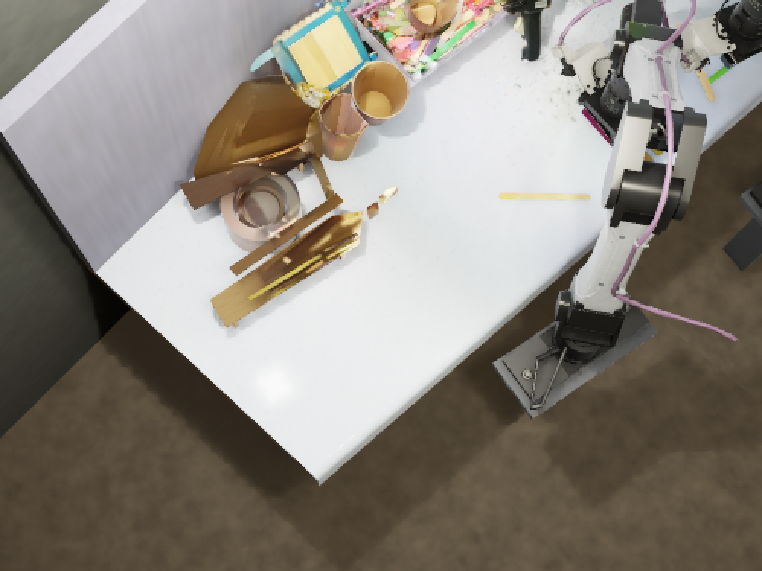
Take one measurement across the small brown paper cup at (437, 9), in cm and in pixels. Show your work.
Physical size ~ 7.7 cm
Edge pixels: (408, 9), (457, 9)
Size in the image = 457 - 408 = 49 px
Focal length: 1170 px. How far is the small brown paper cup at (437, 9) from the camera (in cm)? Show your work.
Depth = focal length * physical size / size in the image = 1170 * 7.7 / 49 = 183.9 cm
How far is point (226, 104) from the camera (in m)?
1.667
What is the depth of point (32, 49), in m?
1.242
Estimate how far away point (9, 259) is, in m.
1.549
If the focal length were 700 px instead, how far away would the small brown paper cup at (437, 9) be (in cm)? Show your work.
Depth = focal length * physical size / size in the image = 700 * 7.7 / 49 = 110.0 cm
